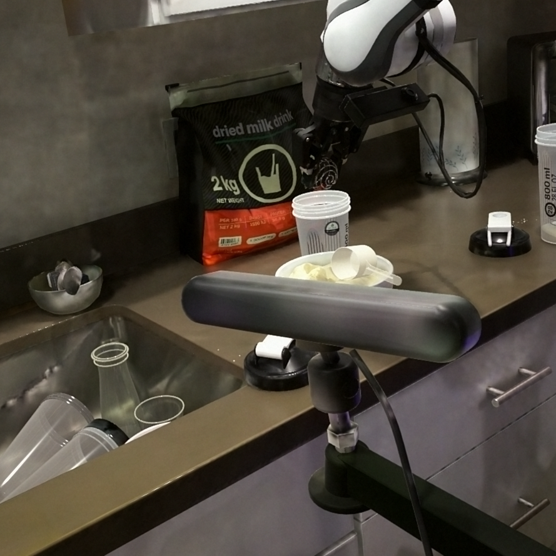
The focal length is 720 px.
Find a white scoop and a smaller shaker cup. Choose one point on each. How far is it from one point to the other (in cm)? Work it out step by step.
White scoop: pixel (355, 261), depth ~ 103.3 cm
Smaller shaker cup: pixel (329, 235), depth ~ 113.6 cm
Gap in the image plane ~ 4.5 cm
Depth gap = 113.6 - 103.3 = 10.3 cm
Straight-line distance = sqrt(gap in the image plane**2 + depth gap**2) = sqrt(4.5**2 + 10.3**2) = 11.2 cm
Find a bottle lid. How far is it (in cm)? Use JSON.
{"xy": [514, 238], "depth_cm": 117.0}
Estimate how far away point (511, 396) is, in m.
1.007
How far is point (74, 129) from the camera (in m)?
1.282
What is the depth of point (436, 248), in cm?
124.8
